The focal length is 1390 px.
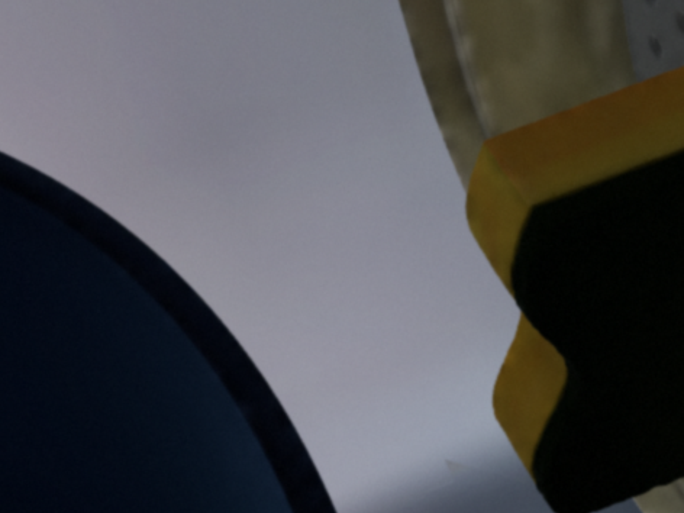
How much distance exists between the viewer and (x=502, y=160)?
284 mm

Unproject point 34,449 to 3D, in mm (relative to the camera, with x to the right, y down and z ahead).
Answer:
(-35, 22, 156)

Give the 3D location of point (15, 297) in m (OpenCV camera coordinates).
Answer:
(-0.033, 0.004, 0.139)

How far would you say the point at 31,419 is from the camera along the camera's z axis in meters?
0.153

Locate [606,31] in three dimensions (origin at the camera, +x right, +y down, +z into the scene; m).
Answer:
(0.072, -0.062, 0.382)

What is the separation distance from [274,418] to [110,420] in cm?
4.0

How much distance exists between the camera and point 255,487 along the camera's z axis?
11.5 centimetres

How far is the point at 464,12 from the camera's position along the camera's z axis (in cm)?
37.5

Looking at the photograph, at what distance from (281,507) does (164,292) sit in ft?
0.068

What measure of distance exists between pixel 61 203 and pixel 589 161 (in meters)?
0.176

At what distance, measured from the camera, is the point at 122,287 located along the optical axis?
120mm

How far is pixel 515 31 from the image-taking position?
15.05 inches

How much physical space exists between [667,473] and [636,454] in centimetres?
1.6

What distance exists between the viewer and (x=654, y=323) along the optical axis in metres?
0.300

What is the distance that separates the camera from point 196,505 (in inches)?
5.37

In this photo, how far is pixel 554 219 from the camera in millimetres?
271
